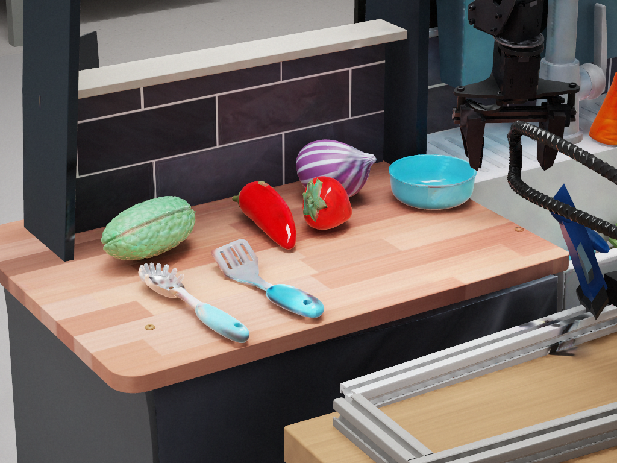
The z-distance from the camera to the green bitter melon at 141,229 is 128 centimeters.
Measured from the camera, the red chili pepper at 258,196 is 137 centimeters away.
From the viewpoint of this photo, the blue bowl at 453,175 is 146 centimeters away.
The z-distance from the camera to the pasta spoon at 159,280 is 127 centimeters.
In this photo, of the tap spout at 563,44 and the spatula at 305,304, the more distant one is the tap spout.
